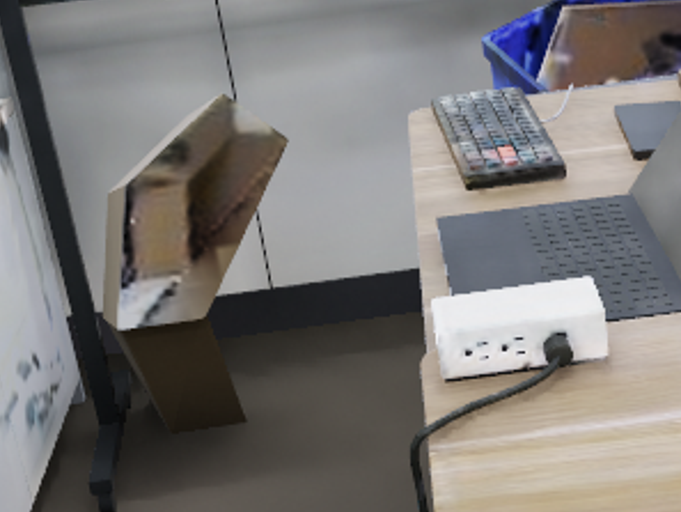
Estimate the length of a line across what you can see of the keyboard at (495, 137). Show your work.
Real span: about 12.0 cm
Opposite edges: (447, 144), (547, 131)
Span in pixels = sqrt((547 - 447)^2 + (144 - 131)^2) = 101 px
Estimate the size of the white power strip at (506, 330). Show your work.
Real span: about 13.9 cm
Opposite edges: (436, 340), (605, 317)
Span in pixels = sqrt((605 - 436)^2 + (340 - 317)^2) = 171 px
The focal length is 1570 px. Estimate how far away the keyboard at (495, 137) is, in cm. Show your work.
Distance from the camera = focal length * real span / span in pixels = 1570 * 12.0 / 101 = 186.5 cm
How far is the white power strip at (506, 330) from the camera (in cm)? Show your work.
Distance from the camera = focal length * real span / span in pixels = 1570 * 13.9 / 171 = 127.6 cm
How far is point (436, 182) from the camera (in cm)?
181.1
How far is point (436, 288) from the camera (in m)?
1.551
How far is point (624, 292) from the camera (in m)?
1.450
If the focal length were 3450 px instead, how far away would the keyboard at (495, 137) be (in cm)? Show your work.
Distance from the camera = focal length * real span / span in pixels = 3450 * 12.0 / 101 = 409.9 cm
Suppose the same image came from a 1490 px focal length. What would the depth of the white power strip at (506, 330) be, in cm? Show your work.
Distance from the camera = focal length * real span / span in pixels = 1490 * 13.9 / 171 = 121.1 cm
